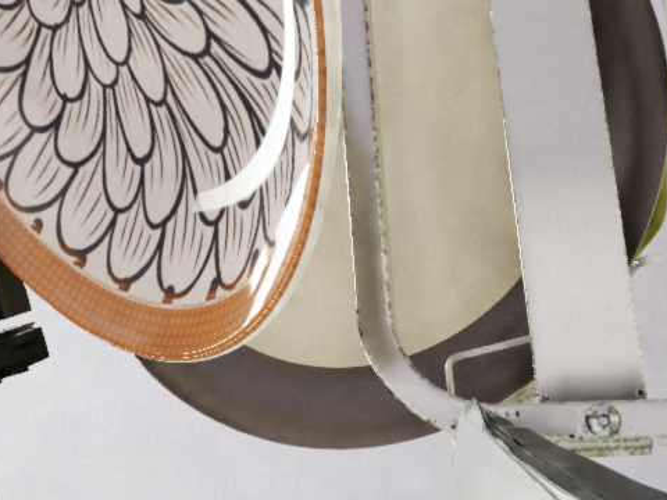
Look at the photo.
- is the silver dish rack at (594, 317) on the gripper's right side
(yes/no)
- yes
- How far to the side of the end effector does the point at (47, 70) lie, in metres?
- left: 0.052 metres
- Could you tell me how far to the left or right the point at (54, 65) is from the fingers, in metres?
- left: 0.049 metres
- In the left-right direction, how far is the point at (571, 103) from the fingers, in metres?
- right: 0.105 metres
- What is the projected distance from the fingertips to the silver dish rack along the approach direction, in metres?
- 0.108 metres
